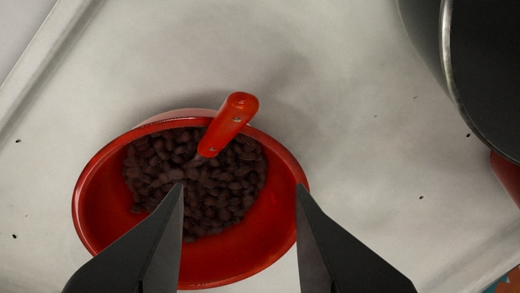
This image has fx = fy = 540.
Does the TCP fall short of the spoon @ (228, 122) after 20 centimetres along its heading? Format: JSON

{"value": false}

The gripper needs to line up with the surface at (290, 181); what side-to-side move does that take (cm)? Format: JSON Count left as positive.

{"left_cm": -3.5}

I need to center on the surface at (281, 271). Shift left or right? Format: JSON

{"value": "right"}

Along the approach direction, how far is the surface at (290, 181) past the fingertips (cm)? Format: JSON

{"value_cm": 15.8}

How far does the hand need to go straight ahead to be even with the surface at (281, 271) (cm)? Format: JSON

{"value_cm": 24.8}

